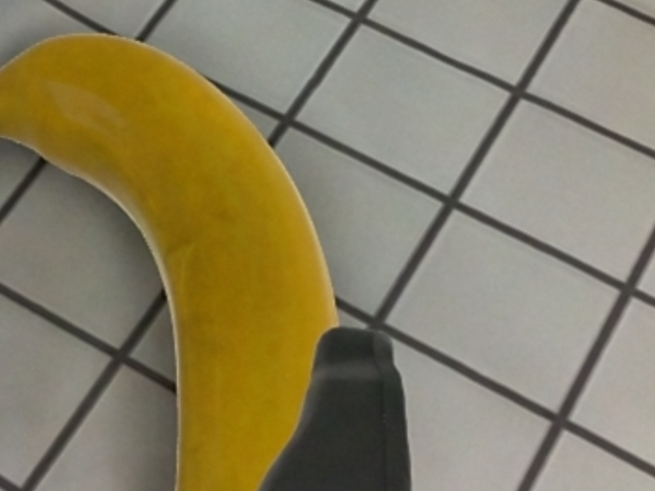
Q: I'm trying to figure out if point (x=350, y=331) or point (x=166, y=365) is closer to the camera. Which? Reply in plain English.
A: Weighing point (x=350, y=331) against point (x=166, y=365) for camera distance, the nearer is point (x=350, y=331).
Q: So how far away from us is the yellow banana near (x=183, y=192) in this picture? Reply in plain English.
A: The camera's distance to the yellow banana near (x=183, y=192) comes out to 0.293 meters.
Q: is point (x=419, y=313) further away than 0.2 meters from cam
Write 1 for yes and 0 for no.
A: 1
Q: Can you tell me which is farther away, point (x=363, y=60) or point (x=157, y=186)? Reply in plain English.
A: Of the pair point (x=363, y=60) and point (x=157, y=186), the one farther out is point (x=363, y=60).
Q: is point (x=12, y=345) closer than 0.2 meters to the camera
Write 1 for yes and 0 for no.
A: 0
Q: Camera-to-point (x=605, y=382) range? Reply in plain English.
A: The estimated depth of point (x=605, y=382) from the camera is 0.317 meters.
